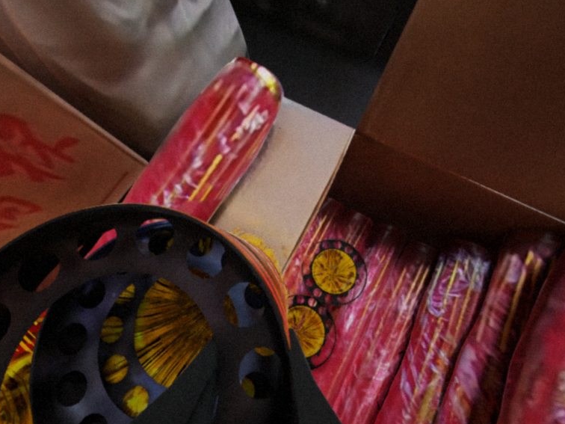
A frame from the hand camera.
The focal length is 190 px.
Which one is less deep in the scene, the pink-red wrapped cylinder at pixel (x=224, y=126) or the black holed ring at pixel (x=50, y=249)?
A: the pink-red wrapped cylinder B: the black holed ring
B
Please tell me whether pixel (x=9, y=3) or pixel (x=531, y=179) is farther from the camera.
A: pixel (x=9, y=3) B: pixel (x=531, y=179)
B
Is pixel (x=75, y=383) at a shallower depth than pixel (x=477, y=140)?
A: Yes B: No
A
